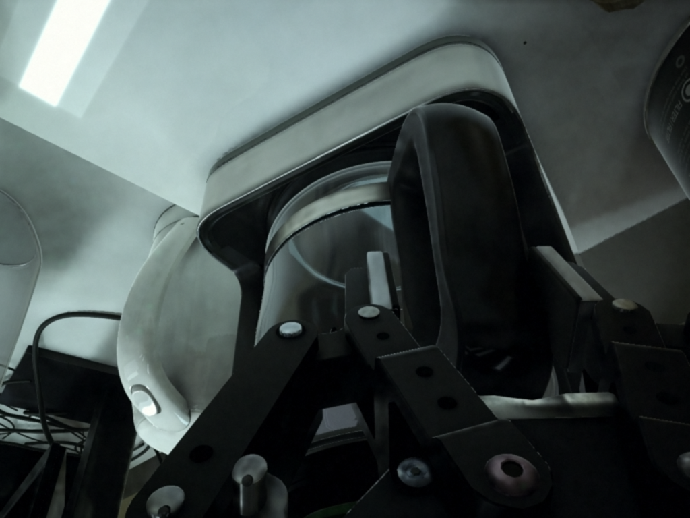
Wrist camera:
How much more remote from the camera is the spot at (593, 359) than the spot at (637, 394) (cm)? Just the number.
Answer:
3.8
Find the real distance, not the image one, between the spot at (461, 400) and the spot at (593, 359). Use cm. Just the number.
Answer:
5.6
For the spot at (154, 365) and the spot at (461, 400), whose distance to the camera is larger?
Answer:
spot at (154, 365)
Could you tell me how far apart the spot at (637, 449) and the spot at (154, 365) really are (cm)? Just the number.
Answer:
37.1
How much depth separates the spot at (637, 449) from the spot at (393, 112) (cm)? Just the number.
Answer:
17.6
